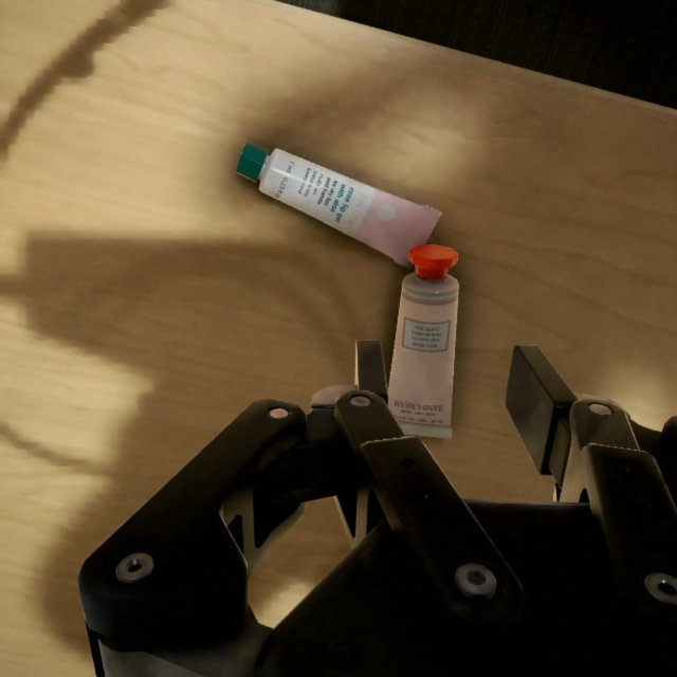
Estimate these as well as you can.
camera-to-pink tube at x=435, y=335 distance - 19.9 cm.
real distance the small white tube at x=276, y=175 to the pink tube at x=435, y=335 - 7.9 cm.
Distance (the spot at pixel x=225, y=663, the spot at pixel x=362, y=67) - 17.4 cm.
distance camera to the spot at pixel x=587, y=74 - 86.5 cm.
range the spot at pixel x=587, y=74 to the spot at pixel x=473, y=379 - 84.3 cm.
line length the spot at pixel x=321, y=186 to the spot at pixel x=281, y=660 - 14.7 cm.
range to the small white tube at x=276, y=175 - 18.0 cm.
